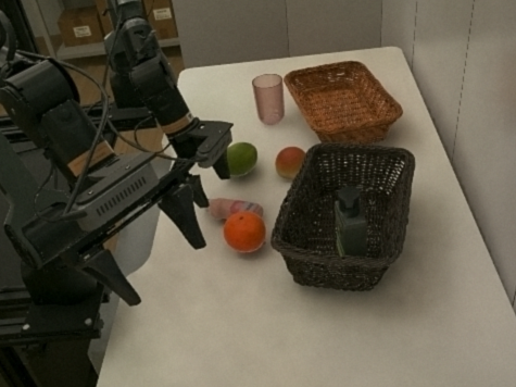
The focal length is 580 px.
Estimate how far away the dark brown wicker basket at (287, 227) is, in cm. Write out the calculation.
Physical span ~ 19.7 cm
Edges: (280, 206), (407, 225)
Apparent span = sqrt((407 - 280)**2 + (225 - 206)**2) = 128 px
Distance from the camera = focal length * physical span / apparent span = 580 * 19.7 / 128 = 89.3 cm
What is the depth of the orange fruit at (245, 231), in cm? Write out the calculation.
Physical span ~ 7.4 cm
Edges: (222, 231), (265, 231)
Apparent span = 265 - 222 = 43 px
Distance from the camera = focal length * physical span / apparent span = 580 * 7.4 / 43 = 99.8 cm
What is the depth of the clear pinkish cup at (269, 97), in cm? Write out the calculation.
Physical span ~ 11.6 cm
Edges: (265, 73), (274, 124)
Apparent span = sqrt((274 - 265)**2 + (124 - 73)**2) = 52 px
Distance from the camera = focal length * physical span / apparent span = 580 * 11.6 / 52 = 129.4 cm
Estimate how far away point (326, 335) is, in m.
0.85
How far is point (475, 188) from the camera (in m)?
1.02
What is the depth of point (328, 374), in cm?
79.4
